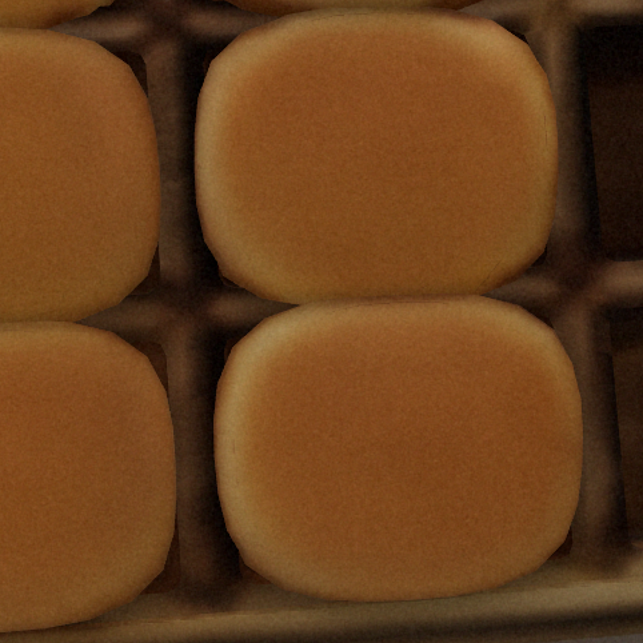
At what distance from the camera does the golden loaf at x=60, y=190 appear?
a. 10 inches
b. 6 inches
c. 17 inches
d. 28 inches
c
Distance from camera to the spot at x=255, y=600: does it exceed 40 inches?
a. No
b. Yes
a
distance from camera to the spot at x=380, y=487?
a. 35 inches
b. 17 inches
b
